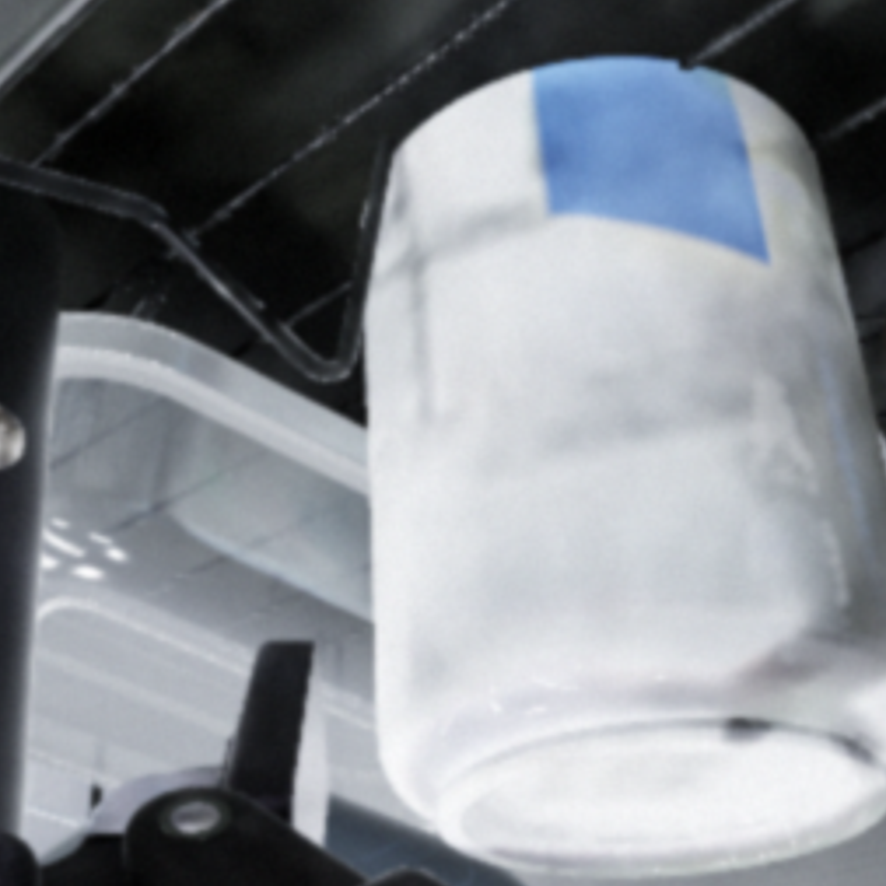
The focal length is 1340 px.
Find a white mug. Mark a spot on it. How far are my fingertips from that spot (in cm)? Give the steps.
Where the fingertips would meet: at (669, 659), depth ≈ 16.8 cm
White mug: at (579, 243), depth ≈ 17.6 cm
Forward = object depth - fingertip depth = 17.6 - 16.8 = 0.8 cm
Right of the fingertips ≈ -1.0 cm
Down from the fingertips ≈ -5.3 cm
Total distance = √(forward² + right² + down²) = √(0.8² + (-1.0)² + (-5.3)²) = 5.5 cm
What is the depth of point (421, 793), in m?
0.173
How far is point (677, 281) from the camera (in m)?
0.171
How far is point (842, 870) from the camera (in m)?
0.402
